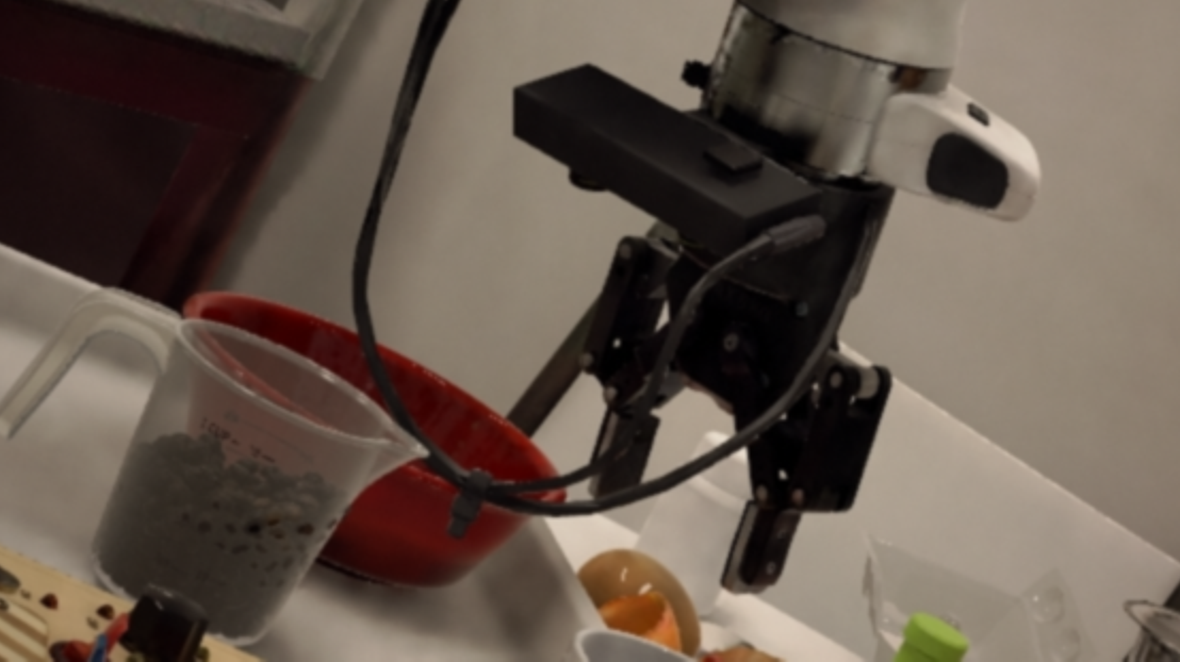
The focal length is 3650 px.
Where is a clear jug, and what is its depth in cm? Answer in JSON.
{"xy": [260, 462], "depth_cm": 119.6}
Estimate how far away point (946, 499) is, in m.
2.127
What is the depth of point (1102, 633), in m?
2.064
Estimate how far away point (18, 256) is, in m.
1.455
